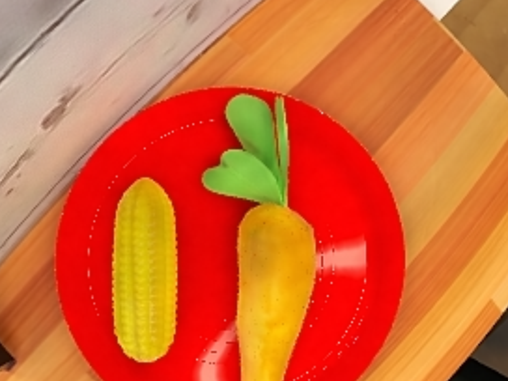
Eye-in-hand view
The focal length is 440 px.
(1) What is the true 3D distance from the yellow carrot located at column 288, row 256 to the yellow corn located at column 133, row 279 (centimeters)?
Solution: 7.2 cm.
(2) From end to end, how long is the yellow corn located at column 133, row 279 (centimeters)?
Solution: 9.0 cm.
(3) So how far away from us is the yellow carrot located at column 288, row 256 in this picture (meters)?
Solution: 0.195 m.
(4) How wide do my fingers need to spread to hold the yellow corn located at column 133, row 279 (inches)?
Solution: 1.2 in.
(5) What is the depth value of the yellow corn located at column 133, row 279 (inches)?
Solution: 7.9 in.
